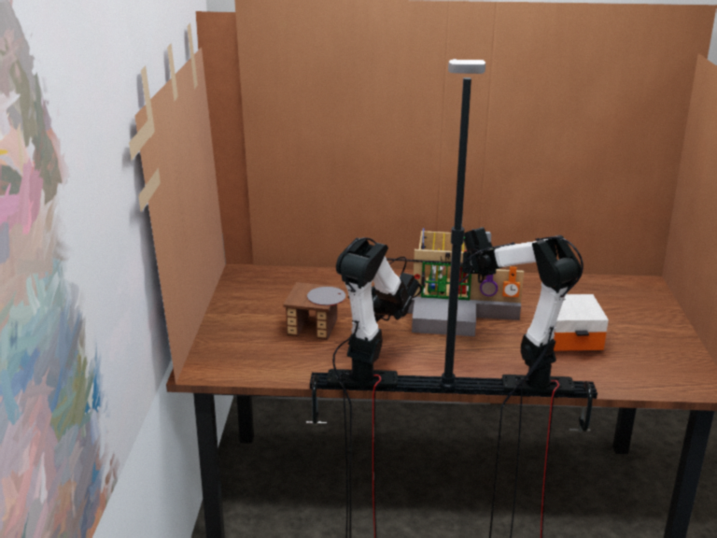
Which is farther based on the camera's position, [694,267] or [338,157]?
[338,157]

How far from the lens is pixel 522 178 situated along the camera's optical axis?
118.72 inches

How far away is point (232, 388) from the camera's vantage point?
2491 millimetres

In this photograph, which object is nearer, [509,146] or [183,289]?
[183,289]

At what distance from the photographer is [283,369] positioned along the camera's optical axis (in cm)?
257.2

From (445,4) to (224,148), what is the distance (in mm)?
900

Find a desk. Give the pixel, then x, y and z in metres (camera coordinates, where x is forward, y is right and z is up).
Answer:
(294, 301), at (2.709, -0.199, -0.100)

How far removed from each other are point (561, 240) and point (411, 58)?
90.3 centimetres

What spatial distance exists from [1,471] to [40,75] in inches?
28.23

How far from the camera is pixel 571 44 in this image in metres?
2.81

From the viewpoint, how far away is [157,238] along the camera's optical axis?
7.648ft

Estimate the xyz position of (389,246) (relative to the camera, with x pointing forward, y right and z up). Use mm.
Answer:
(3146, 113, 83)

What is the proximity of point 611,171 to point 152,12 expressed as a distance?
1.60 metres

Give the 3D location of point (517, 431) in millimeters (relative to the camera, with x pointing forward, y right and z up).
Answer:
(3526, 645, -656)

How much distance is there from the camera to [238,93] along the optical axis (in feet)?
9.69

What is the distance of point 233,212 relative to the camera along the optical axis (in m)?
3.14

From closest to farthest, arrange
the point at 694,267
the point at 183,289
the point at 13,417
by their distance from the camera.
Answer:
1. the point at 13,417
2. the point at 183,289
3. the point at 694,267

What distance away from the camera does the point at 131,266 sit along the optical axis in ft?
7.26

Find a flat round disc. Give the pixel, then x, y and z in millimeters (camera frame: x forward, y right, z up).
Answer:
[326,292], at (2753, -102, -75)
